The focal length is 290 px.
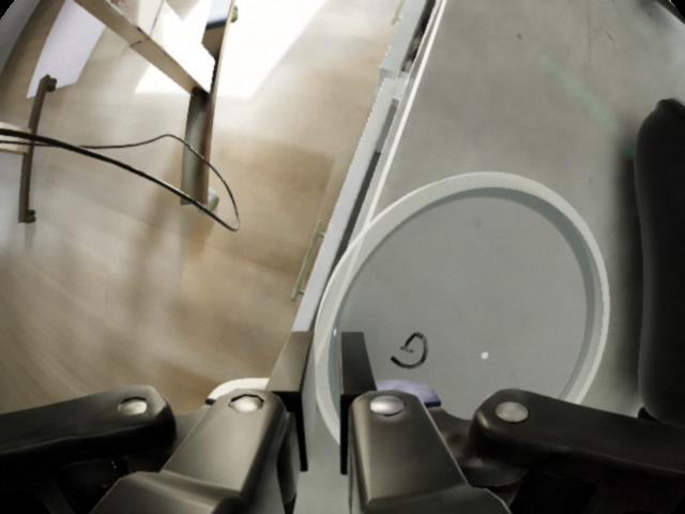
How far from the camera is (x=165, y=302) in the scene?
715 mm

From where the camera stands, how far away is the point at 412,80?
268mm

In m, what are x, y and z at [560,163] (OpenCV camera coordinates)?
(0.082, -0.035, 0.082)

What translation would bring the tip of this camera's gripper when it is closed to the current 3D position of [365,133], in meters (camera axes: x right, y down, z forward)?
(0.030, -0.169, 0.214)

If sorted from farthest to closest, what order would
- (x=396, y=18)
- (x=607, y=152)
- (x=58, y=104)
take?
1. (x=58, y=104)
2. (x=396, y=18)
3. (x=607, y=152)

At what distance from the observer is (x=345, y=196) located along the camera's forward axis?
305mm

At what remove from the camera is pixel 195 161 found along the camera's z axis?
0.597m

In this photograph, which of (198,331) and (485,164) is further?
(198,331)

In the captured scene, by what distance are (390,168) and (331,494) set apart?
132 mm

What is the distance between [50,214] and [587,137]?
1.389 metres

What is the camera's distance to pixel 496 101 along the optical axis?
0.265 feet

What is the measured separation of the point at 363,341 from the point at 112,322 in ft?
3.374

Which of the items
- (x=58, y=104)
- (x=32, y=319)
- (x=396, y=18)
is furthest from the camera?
(x=32, y=319)

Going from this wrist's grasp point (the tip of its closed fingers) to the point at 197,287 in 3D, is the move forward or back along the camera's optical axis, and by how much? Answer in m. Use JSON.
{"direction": "forward", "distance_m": 0.626}

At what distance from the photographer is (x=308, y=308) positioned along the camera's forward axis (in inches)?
12.55

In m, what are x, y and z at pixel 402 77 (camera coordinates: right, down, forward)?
(0.082, -0.242, 0.330)

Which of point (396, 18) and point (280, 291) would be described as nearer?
point (396, 18)

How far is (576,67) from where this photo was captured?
7.8 centimetres

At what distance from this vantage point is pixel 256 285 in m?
0.706

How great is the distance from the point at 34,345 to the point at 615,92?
1.813m

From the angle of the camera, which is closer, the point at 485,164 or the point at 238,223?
the point at 485,164

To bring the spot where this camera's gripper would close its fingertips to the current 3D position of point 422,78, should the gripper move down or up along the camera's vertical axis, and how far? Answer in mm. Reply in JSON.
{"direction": "up", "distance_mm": 91}

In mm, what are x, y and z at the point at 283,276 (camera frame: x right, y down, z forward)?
(-148, 49, 703)

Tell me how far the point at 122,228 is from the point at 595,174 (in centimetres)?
99.4

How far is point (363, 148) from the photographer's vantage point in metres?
0.299

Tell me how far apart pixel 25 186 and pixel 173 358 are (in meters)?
0.961

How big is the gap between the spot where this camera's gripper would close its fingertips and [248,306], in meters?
0.679
